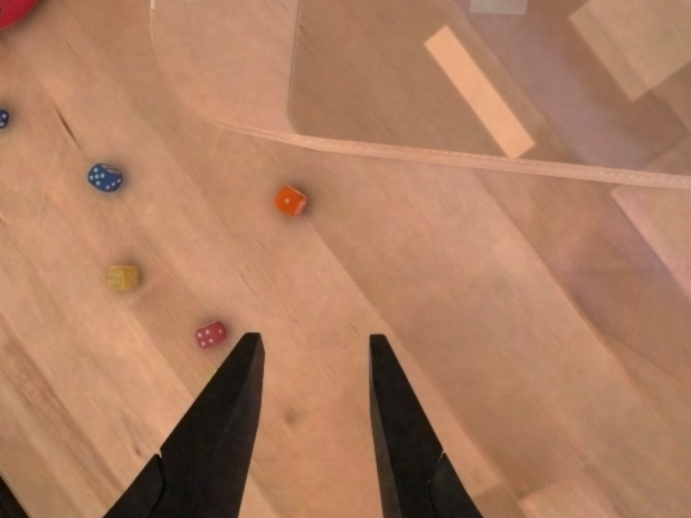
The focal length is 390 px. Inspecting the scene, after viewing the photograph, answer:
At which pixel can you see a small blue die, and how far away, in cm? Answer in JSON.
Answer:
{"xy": [105, 181], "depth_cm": 24.9}

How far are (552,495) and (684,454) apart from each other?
0.07m

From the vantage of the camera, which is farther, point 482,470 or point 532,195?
point 482,470

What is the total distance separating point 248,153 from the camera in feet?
0.80

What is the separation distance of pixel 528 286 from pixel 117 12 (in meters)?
0.31

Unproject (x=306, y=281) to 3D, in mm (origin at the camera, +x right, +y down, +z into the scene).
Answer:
(-24, 14, 244)

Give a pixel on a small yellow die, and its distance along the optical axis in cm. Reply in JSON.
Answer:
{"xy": [117, 280], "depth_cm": 25.4}

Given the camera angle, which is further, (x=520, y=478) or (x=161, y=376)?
(x=161, y=376)

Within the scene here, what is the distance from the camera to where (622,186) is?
0.667 feet

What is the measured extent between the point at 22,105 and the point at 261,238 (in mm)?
197

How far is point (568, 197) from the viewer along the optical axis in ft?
0.69

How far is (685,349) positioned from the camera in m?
0.20

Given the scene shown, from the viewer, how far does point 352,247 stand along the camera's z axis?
0.24 m

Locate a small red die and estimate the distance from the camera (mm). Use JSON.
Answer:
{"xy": [214, 333], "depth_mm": 245}

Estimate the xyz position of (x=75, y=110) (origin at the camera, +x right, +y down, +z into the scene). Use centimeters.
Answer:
(-18.4, -10.1, 26.4)

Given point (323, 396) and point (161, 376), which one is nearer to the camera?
point (323, 396)

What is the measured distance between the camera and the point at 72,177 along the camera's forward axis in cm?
27.0

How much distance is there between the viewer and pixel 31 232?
28.1cm

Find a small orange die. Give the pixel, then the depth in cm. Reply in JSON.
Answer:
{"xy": [287, 205], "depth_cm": 22.6}

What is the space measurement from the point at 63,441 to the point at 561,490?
348 millimetres

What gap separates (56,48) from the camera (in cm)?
26.2
